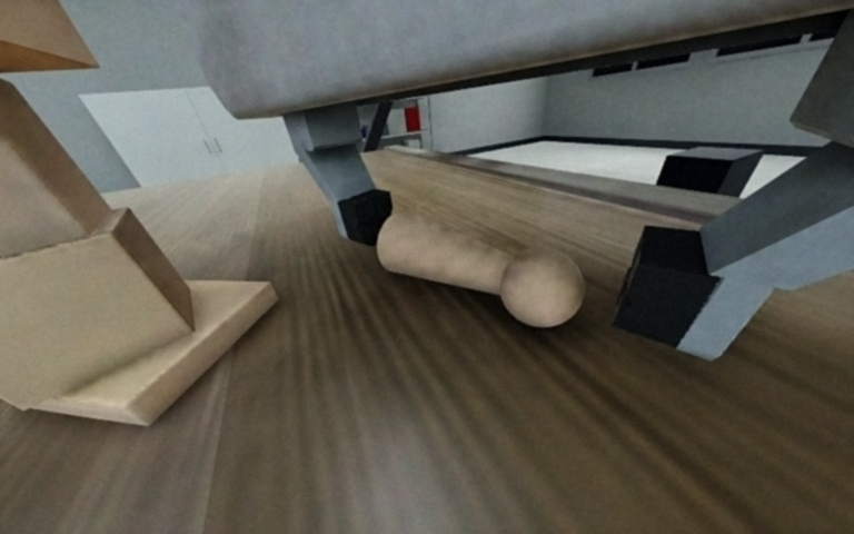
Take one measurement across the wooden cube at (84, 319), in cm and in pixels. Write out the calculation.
Actual size ≈ 3.1 cm
Edges: (50, 245), (108, 371)
Apparent size = sqrt((108 - 50)^2 + (371 - 245)^2) = 139 px
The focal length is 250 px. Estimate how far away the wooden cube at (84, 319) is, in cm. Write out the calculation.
Depth = focal length * actual size / apparent size = 250 * 3.1 / 139 = 5.6 cm
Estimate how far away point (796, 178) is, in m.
0.04
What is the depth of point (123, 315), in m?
0.06
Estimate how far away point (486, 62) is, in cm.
3.5
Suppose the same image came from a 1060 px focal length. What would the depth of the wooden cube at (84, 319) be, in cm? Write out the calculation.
Depth = focal length * actual size / apparent size = 1060 * 3.1 / 139 = 23.6 cm
